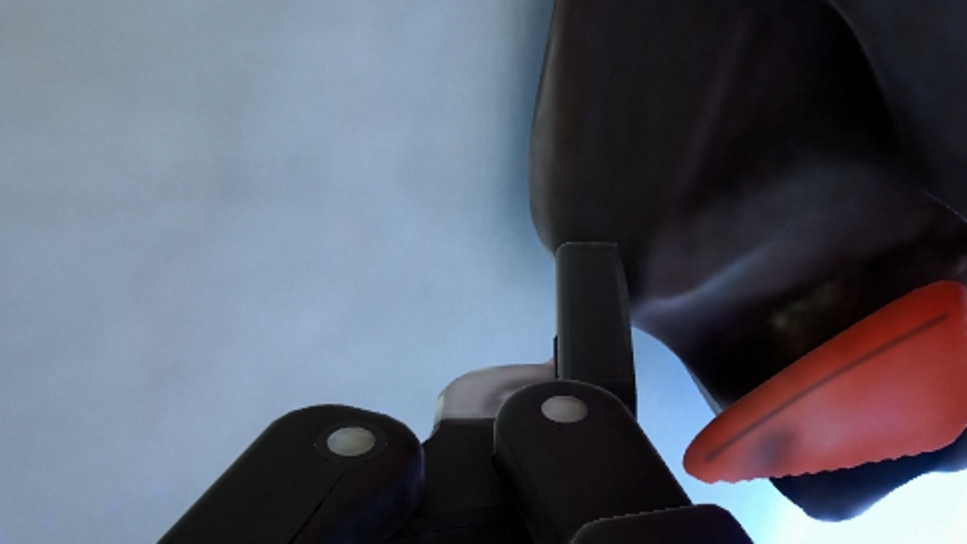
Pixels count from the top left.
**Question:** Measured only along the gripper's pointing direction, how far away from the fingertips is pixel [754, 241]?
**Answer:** Something like 0.047m.

